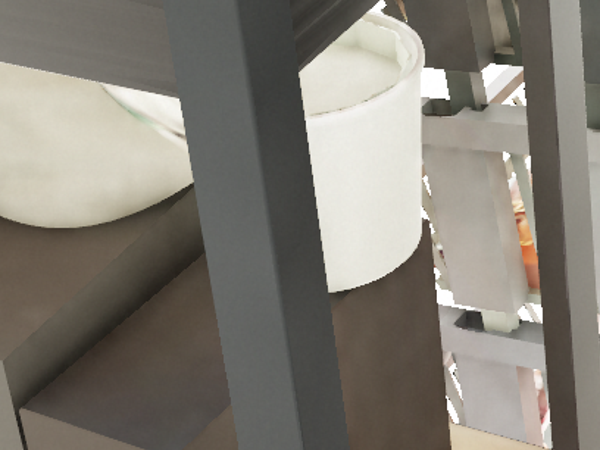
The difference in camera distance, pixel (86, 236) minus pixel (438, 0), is -0.256 m.
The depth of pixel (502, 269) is 1.505 m.
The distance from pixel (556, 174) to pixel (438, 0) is 0.286 m.
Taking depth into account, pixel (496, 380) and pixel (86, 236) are 0.491 m apart.
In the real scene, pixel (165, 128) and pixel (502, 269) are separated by 0.413 m, point to point.
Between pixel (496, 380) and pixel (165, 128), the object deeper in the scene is pixel (496, 380).
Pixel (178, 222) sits 1.196 m from the camera.
